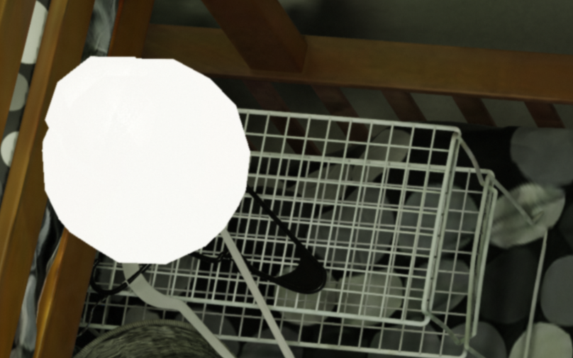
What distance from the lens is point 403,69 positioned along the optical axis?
443.3 cm

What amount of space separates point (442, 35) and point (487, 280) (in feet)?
3.646

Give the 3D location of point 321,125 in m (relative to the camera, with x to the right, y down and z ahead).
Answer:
(0.057, -0.087, 5.480)

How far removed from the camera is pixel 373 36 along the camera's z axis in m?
5.515

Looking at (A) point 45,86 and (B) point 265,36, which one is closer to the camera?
(A) point 45,86

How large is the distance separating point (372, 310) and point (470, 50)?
36.6cm

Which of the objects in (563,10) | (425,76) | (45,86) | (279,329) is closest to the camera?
(45,86)

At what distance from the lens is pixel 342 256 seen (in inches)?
176.60

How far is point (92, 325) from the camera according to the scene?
440.9 centimetres

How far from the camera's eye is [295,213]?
451.2 centimetres

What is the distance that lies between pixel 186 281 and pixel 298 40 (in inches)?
14.38

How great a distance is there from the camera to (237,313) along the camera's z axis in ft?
14.850

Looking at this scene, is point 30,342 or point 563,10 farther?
point 563,10

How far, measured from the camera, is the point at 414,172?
4458 millimetres

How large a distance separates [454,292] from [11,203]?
0.796 m

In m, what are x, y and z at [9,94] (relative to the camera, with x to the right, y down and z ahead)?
(-0.296, -0.090, 3.631)

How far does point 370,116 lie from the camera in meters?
5.462
